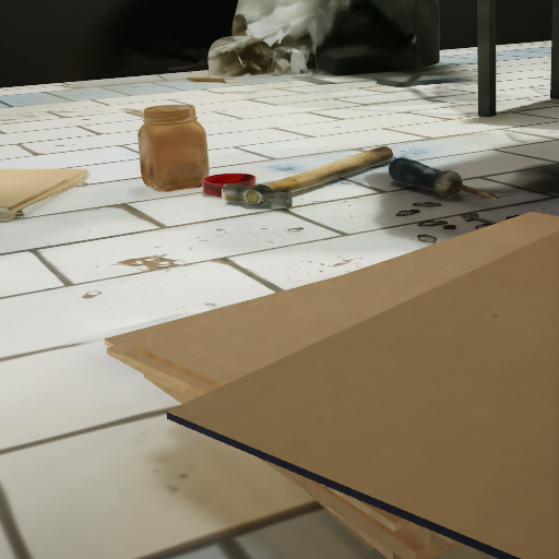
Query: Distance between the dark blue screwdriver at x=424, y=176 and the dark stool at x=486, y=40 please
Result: 23.5 in.
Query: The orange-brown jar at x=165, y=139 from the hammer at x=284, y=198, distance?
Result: 7.0 in.
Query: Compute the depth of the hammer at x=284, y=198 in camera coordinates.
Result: 38.5 in.
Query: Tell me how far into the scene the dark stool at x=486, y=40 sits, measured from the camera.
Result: 59.8 in.
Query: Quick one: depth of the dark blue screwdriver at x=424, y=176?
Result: 40.2 in.
